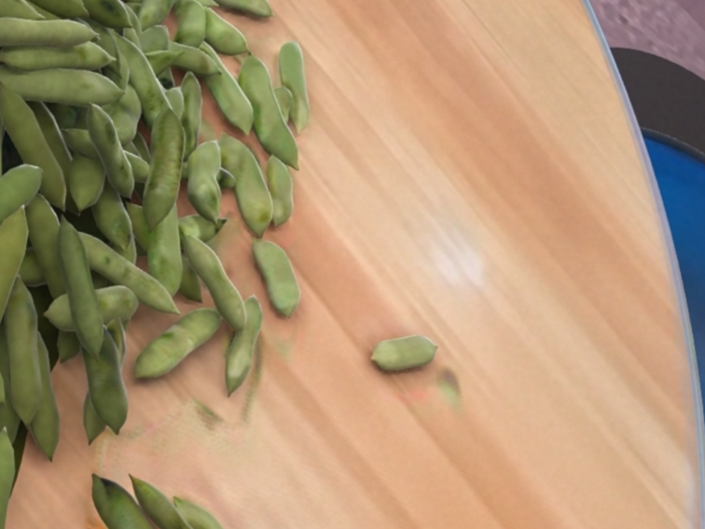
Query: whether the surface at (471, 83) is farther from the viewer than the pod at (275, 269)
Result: Yes.
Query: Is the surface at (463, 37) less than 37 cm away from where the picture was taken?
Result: No.
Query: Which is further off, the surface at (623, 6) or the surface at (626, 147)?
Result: The surface at (623, 6).
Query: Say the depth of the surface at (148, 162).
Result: 59.3 cm.
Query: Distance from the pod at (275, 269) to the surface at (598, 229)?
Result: 18.7 cm.
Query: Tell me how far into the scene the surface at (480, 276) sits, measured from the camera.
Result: 67.5 cm.
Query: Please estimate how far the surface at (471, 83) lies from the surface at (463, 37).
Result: 2.7 cm.
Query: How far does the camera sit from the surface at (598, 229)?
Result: 72.9 cm.
